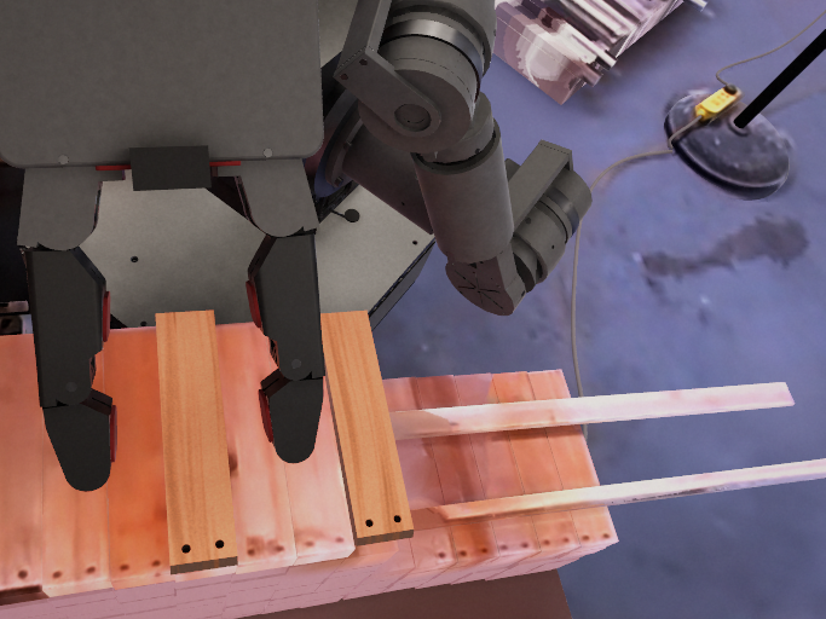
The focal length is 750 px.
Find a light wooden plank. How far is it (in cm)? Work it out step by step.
Pixel: (196, 491)
Opposite edges: (189, 312), (204, 570)
Span in pixels = sqrt((204 - 189)^2 + (570 - 312)^2) = 258 px
True span: about 18.3 cm
Depth = focal length * true span / span in pixels = 750 * 18.3 / 258 = 53.2 cm
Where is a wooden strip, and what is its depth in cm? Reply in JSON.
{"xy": [653, 491], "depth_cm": 73.8}
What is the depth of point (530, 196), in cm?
73.2
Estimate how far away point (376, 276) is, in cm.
129.9
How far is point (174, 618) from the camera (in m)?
0.683
